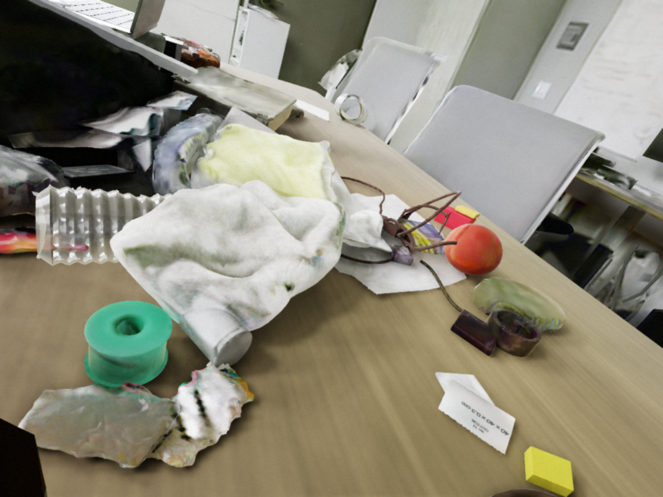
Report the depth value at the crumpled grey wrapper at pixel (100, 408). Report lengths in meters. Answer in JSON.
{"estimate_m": 0.199}

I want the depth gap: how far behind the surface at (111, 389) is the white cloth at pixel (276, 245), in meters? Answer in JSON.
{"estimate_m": 0.090}

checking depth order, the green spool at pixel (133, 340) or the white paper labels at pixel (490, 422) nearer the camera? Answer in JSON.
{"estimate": "green spool"}

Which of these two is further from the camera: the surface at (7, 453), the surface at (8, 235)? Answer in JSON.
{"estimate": "surface at (8, 235)"}

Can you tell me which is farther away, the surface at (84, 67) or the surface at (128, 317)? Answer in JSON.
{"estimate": "surface at (84, 67)"}

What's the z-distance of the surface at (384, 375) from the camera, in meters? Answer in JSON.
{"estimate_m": 0.297}

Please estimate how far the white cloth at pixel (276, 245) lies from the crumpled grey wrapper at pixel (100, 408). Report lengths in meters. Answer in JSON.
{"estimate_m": 0.158}

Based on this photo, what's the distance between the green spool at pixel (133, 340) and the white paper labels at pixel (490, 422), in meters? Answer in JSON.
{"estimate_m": 0.265}

